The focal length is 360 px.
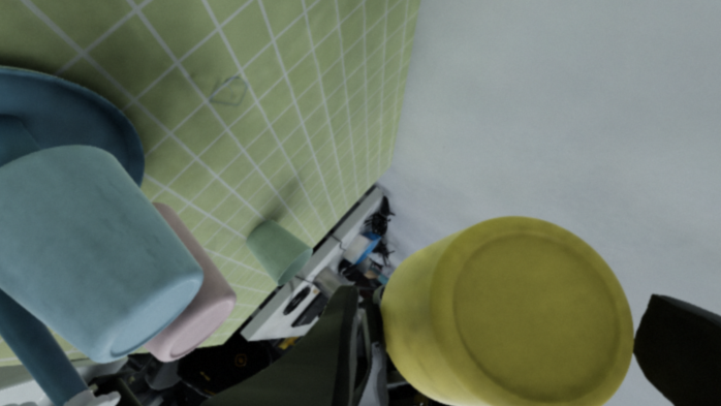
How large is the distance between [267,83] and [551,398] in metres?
0.330

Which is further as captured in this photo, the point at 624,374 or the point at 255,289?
the point at 255,289

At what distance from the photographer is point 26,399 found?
369 mm

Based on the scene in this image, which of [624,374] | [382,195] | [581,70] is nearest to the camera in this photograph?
[624,374]

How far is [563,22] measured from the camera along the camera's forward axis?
1.252 ft

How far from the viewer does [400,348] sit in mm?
147

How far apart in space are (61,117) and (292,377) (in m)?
0.238

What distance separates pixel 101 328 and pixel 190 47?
0.196 metres

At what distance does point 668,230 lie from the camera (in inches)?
19.62

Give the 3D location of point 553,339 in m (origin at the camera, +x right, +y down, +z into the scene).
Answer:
(0.053, 0.038, 0.103)

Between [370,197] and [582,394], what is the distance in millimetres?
1103

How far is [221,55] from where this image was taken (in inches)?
10.96

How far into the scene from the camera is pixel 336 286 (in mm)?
1189

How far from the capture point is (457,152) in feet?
2.336

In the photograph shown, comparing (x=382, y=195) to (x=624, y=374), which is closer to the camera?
(x=624, y=374)

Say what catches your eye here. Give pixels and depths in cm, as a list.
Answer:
- yellow cup [531, 339]: 10.2 cm
- green cup [277, 263]: 51.9 cm

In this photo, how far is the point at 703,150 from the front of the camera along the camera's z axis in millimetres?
385

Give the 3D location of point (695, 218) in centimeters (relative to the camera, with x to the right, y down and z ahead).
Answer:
(40.4, 1.8, 45.5)
